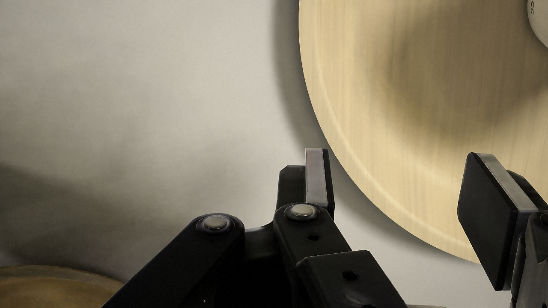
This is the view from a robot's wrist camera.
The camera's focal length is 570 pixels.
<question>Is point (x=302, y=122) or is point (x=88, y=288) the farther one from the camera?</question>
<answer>Point (x=88, y=288)</answer>
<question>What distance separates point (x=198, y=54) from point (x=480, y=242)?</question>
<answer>178 mm</answer>
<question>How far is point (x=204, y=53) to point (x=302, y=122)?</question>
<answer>61 mm</answer>
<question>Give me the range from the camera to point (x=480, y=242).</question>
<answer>148 mm</answer>
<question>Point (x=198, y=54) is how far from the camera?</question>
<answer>283 mm</answer>
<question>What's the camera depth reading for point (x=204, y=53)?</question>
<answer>282 mm</answer>
